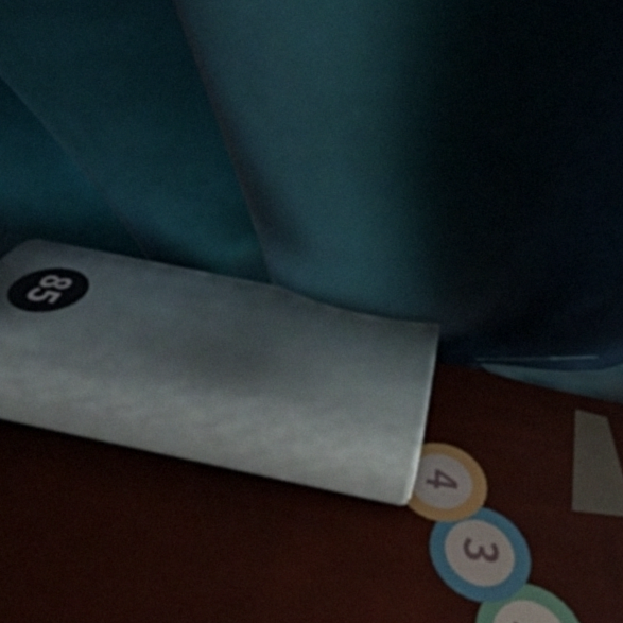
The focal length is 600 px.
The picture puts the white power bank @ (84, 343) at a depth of 18.4cm.
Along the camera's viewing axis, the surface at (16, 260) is 21.5cm out.
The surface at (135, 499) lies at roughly 17.2cm from the camera.
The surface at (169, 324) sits 19.2cm from the camera.
